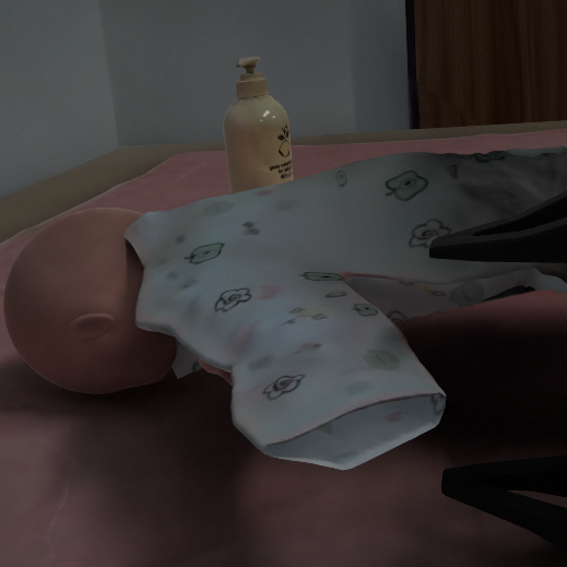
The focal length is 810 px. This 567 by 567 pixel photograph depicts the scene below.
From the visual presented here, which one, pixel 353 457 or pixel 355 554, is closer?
pixel 353 457

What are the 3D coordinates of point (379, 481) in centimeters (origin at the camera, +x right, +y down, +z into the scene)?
(4.5, 9.3, 38.9)

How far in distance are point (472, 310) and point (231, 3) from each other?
94.4 centimetres

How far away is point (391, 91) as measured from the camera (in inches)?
67.73

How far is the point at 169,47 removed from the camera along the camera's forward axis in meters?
1.412

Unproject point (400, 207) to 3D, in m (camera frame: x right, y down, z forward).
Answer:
(0.059, -0.038, 0.410)

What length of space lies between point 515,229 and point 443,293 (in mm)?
97

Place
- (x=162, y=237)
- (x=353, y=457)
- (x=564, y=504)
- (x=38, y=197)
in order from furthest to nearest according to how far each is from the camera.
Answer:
(x=38, y=197)
(x=162, y=237)
(x=564, y=504)
(x=353, y=457)

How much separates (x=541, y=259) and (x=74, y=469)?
26.9cm

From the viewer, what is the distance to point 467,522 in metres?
0.354

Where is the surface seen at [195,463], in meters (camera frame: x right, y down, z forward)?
(-0.045, 0.092, 0.417)

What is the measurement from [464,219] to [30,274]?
0.239 metres

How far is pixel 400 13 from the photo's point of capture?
1814 mm

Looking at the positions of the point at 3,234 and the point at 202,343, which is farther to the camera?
the point at 3,234

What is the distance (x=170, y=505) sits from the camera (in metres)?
0.383

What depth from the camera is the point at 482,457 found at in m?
0.402

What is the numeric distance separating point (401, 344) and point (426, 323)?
0.925 feet

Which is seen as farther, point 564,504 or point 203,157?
point 203,157

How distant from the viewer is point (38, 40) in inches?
48.63

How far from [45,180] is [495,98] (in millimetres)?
1119

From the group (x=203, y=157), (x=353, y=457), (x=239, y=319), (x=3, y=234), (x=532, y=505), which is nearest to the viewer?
(x=353, y=457)

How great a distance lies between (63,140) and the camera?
131.0 centimetres

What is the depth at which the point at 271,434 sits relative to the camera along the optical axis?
9.55 inches
